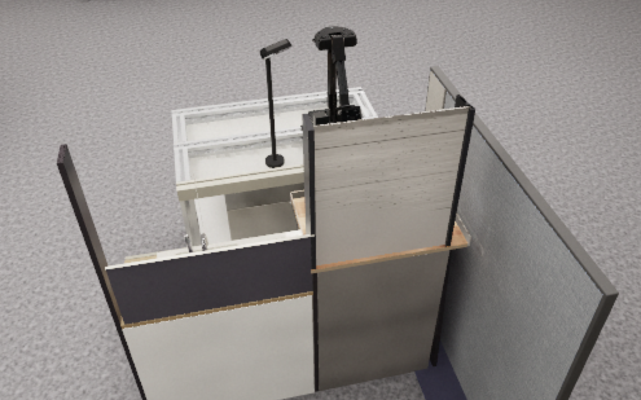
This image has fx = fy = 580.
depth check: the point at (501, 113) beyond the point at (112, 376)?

yes

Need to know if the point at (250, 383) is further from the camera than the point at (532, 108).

no

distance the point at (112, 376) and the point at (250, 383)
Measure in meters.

approx. 0.46 m

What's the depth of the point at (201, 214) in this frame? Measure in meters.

approx. 2.06 m

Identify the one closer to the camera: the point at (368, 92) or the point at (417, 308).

the point at (417, 308)

